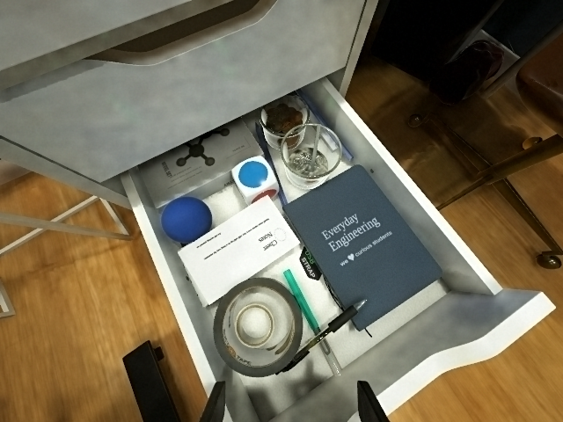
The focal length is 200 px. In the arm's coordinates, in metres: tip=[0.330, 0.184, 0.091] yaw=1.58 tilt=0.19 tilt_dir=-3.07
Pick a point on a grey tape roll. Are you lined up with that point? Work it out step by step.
Grey tape roll: at (284, 352)
Going straight down, the gripper lands at: (287, 333)
Error right in the picture ≈ -0.004 m
Error up in the picture ≈ -0.007 m
Picture right, in the arm's axes = (cos(yaw), sin(yaw)) = (cos(1.58), sin(1.58)) = (-0.009, 1.000)
Picture up, in the arm's axes = (-sin(yaw), cos(yaw)) = (-1.000, -0.009)
Move = error right × picture right + error up × picture up = -0.004 × (-0.009, 1.000) + (-0.007) × (-1.000, -0.009) = (0.007, -0.004) m
New position = tip + move = (0.330, 0.184) + (0.007, -0.004) = (0.337, 0.180) m
Distance to move = √(0.007² + (-0.004)²) = 0.008 m
Lined up (within 0.02 m)? 0.008 < 0.02, so yes
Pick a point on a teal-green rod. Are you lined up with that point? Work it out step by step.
Teal-green rod: at (299, 299)
Going straight down, the gripper lands at: (287, 333)
Error right in the picture ≈ 0.015 m
Error up in the picture ≈ 0.041 m
Picture right, in the arm's axes = (cos(yaw), sin(yaw)) = (cos(1.58), sin(1.58)) = (-0.009, 1.000)
Picture up, in the arm's axes = (-sin(yaw), cos(yaw)) = (-1.000, -0.009)
Move = error right × picture right + error up × picture up = 0.015 × (-0.009, 1.000) + 0.041 × (-1.000, -0.009) = (-0.041, 0.015) m
New position = tip + move = (0.330, 0.184) + (-0.041, 0.015) = (0.289, 0.199) m
Distance to move = √((-0.041)² + 0.015²) = 0.044 m
Lined up (within 0.02 m)? 0.044 ≥ 0.02, so no
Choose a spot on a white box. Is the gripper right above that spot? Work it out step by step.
White box: at (252, 229)
Going straight down, the gripper lands at: (287, 333)
Error right in the picture ≈ -0.047 m
Error up in the picture ≈ 0.128 m
Picture right, in the arm's axes = (cos(yaw), sin(yaw)) = (cos(1.58), sin(1.58)) = (-0.009, 1.000)
Picture up, in the arm's axes = (-sin(yaw), cos(yaw)) = (-1.000, -0.009)
Move = error right × picture right + error up × picture up = -0.047 × (-0.009, 1.000) + 0.128 × (-1.000, -0.009) = (-0.128, -0.048) m
New position = tip + move = (0.330, 0.184) + (-0.128, -0.048) = (0.202, 0.136) m
Distance to move = √((-0.128)² + (-0.048)²) = 0.137 m
Lined up (within 0.02 m)? 0.137 ≥ 0.02, so no
